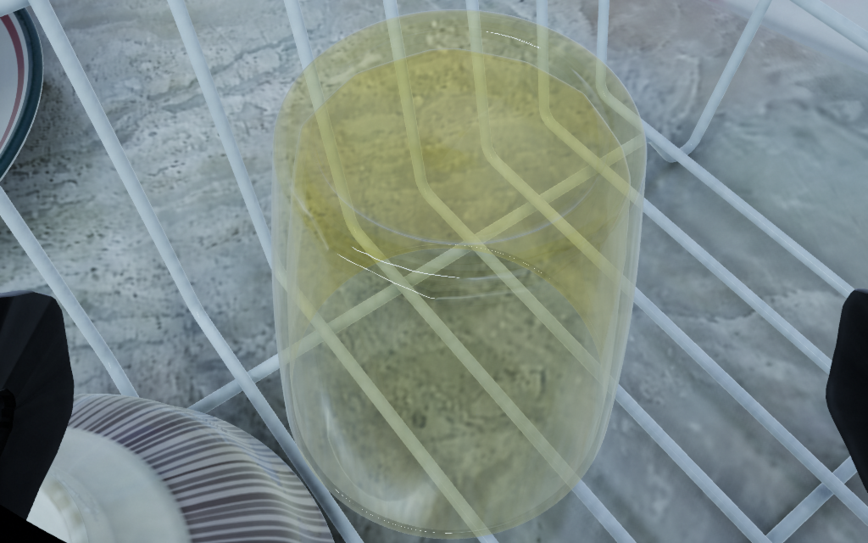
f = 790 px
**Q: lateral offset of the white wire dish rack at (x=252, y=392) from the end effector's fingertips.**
48 mm to the left

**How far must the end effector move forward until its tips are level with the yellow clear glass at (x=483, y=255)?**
23 mm

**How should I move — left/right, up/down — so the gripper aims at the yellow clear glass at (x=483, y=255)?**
5 mm to the right / 5 mm up

